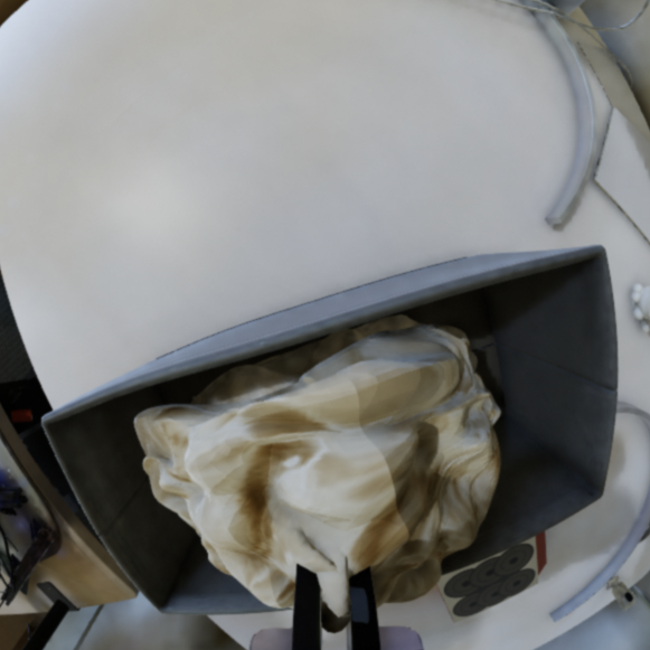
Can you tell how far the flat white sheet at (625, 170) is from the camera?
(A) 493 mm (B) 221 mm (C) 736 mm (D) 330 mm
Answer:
B
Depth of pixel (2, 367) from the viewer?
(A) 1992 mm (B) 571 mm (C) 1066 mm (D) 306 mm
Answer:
C
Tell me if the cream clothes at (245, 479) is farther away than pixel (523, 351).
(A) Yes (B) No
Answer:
B
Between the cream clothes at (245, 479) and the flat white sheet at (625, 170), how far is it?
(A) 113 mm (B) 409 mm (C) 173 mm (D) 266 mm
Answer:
B
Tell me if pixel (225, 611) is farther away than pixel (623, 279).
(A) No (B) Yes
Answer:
A
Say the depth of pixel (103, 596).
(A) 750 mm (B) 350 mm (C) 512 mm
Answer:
B
